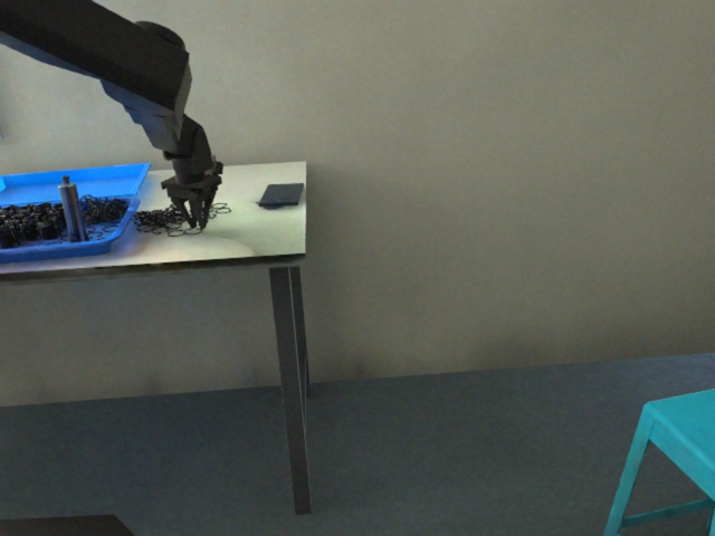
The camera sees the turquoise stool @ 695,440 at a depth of 117 centimeters.
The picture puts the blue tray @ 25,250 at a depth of 122 centimeters.
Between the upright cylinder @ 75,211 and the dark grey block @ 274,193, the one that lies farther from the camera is the dark grey block.
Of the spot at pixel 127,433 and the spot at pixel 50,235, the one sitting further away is the spot at pixel 127,433.
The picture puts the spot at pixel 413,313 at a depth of 208 centimeters.
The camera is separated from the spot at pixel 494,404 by 200 centimeters.
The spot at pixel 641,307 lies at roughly 213 centimeters from the camera.
